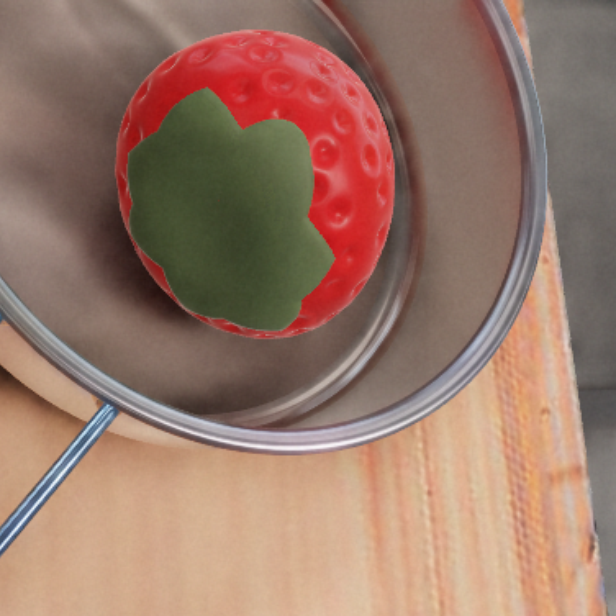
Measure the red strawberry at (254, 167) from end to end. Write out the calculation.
Actual size ≈ 4.0 cm
Opposite edges: (235, 31), (278, 337)
Apparent size = sqrt((278 - 235)^2 + (337 - 31)^2) = 309 px
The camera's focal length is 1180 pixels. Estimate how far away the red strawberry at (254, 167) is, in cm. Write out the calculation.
Distance from the camera = focal length * actual size / apparent size = 1180 * 4.0 / 309 = 15.3 cm
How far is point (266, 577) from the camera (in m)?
0.176
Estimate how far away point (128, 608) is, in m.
0.165
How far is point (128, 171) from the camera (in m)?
0.154
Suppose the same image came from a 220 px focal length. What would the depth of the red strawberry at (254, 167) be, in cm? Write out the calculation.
Distance from the camera = focal length * actual size / apparent size = 220 * 4.0 / 309 = 2.8 cm
